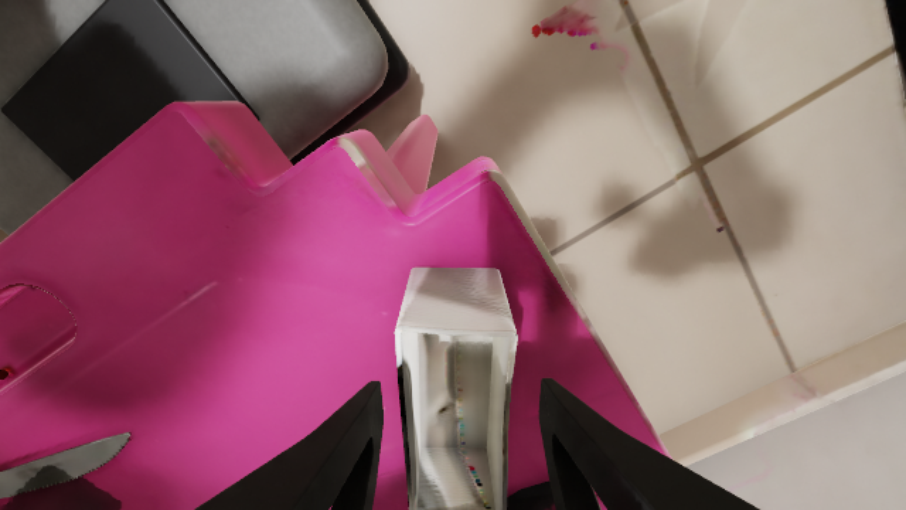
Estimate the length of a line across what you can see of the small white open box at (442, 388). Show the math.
Actual size: about 3.1 cm
Opposite edges: (398, 388), (511, 388)
Size in pixels = 511 - 398 = 113 px
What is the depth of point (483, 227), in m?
0.137
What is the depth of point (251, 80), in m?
0.376
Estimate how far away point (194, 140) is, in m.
0.127
